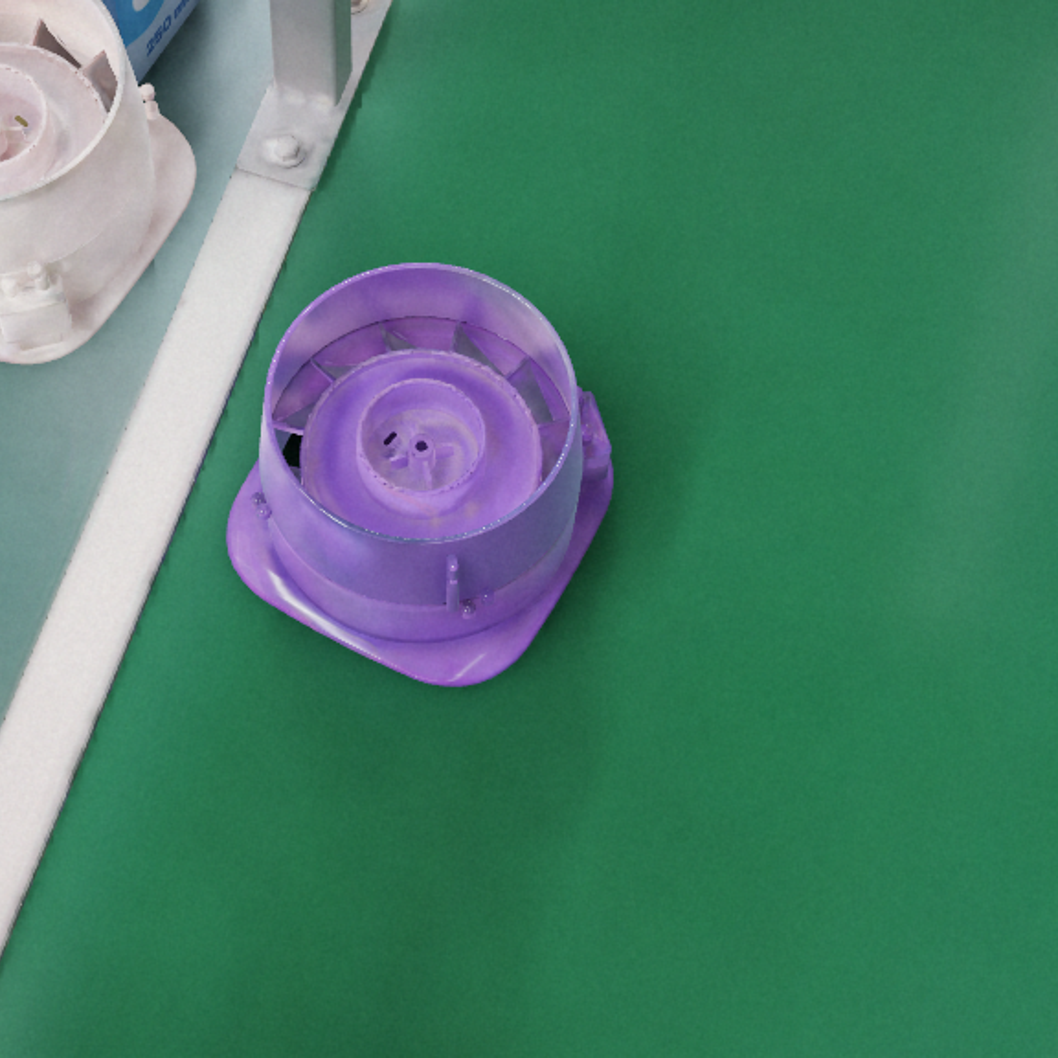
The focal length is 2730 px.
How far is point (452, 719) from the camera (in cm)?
107.7
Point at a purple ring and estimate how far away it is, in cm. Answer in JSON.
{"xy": [346, 305], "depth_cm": 106.1}
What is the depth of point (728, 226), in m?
1.169
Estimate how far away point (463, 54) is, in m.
1.200
